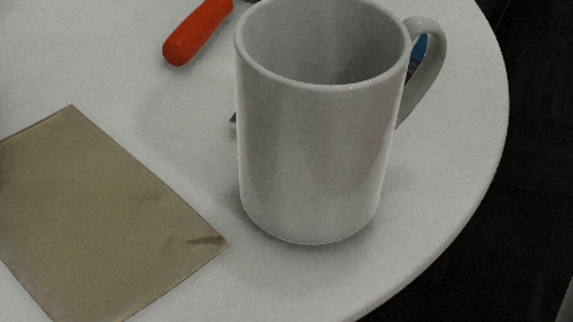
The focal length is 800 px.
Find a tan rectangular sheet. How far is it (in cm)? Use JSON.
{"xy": [105, 220], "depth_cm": 47.9}
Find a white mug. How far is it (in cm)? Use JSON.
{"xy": [332, 63], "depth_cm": 47.2}
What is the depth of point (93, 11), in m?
0.650
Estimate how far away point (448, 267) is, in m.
1.382
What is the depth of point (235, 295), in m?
0.439
